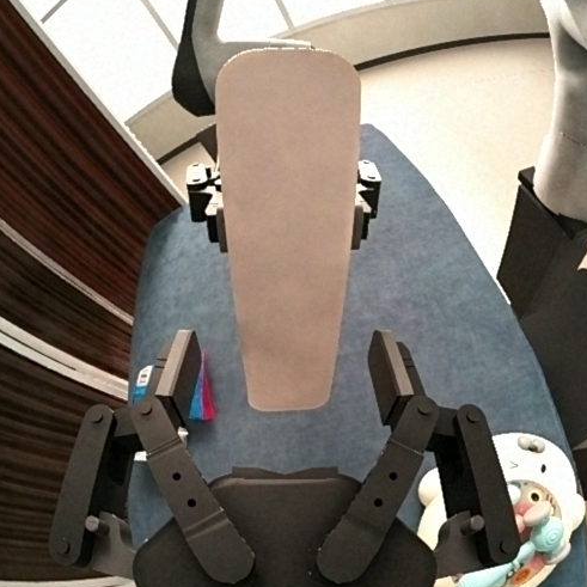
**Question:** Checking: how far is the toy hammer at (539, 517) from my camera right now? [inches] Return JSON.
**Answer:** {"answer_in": 6.4}

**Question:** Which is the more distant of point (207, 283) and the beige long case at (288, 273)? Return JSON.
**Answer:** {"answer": "point (207, 283)"}

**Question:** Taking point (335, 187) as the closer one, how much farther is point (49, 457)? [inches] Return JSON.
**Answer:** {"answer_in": 10.5}

